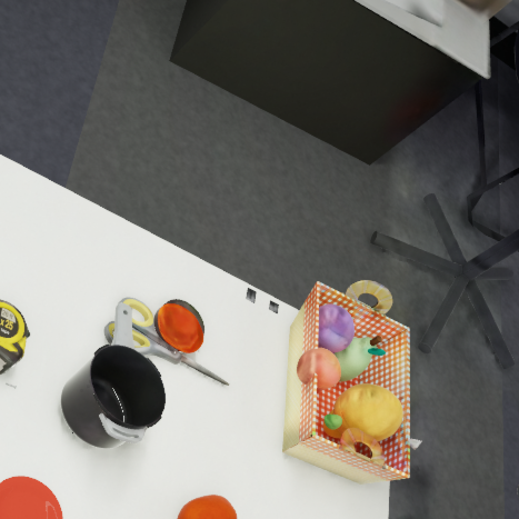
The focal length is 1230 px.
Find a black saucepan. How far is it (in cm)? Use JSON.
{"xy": [100, 411], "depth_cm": 149.2}
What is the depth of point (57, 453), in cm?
152.3
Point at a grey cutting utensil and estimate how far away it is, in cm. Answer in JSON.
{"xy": [155, 348], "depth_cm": 168.8}
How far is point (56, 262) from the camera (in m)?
1.662
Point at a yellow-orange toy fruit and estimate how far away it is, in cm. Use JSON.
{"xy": [367, 407], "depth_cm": 173.2}
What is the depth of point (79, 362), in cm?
160.9
